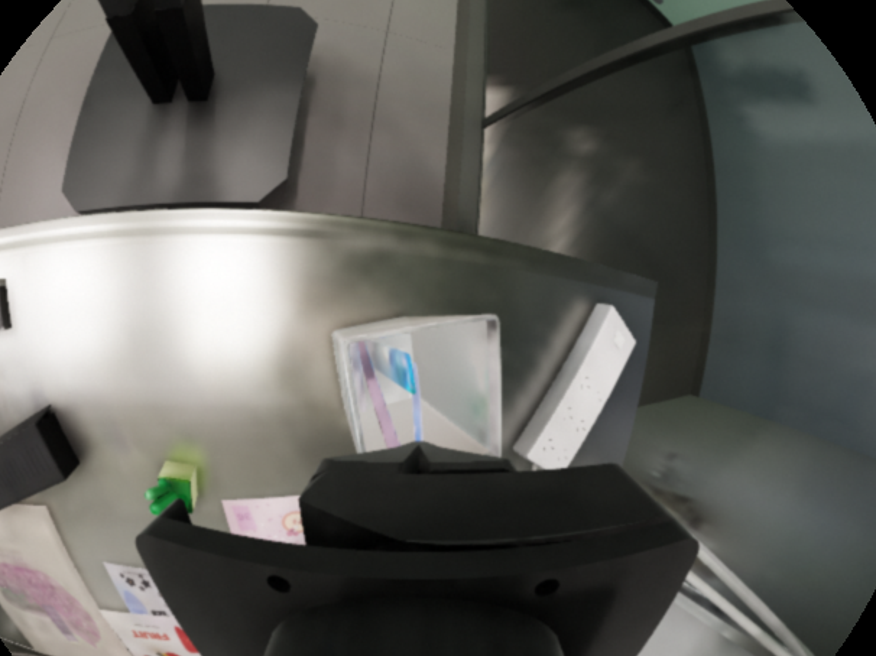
Which direction, left or right, aligns the end effector with the white power strip located at column 584, row 385?
Right.
How far past the fingertips, in the pointing direction, is the white power strip located at column 584, row 385?
About 21.1 cm.
